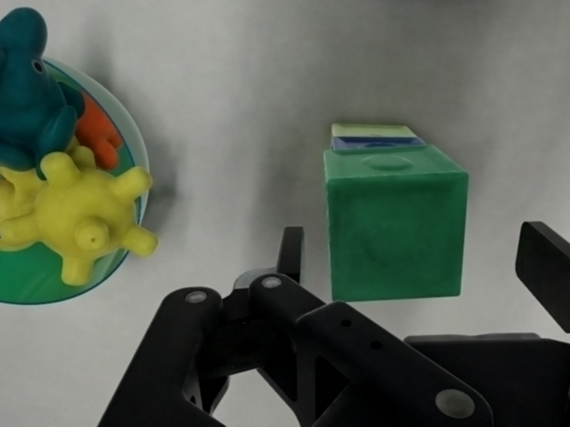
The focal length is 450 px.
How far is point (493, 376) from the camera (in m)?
0.086
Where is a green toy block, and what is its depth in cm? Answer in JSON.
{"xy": [405, 209], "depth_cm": 17.3}
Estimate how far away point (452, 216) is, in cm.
17.4
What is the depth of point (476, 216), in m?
0.350
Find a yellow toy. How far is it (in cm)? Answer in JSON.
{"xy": [97, 205], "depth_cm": 22.4}
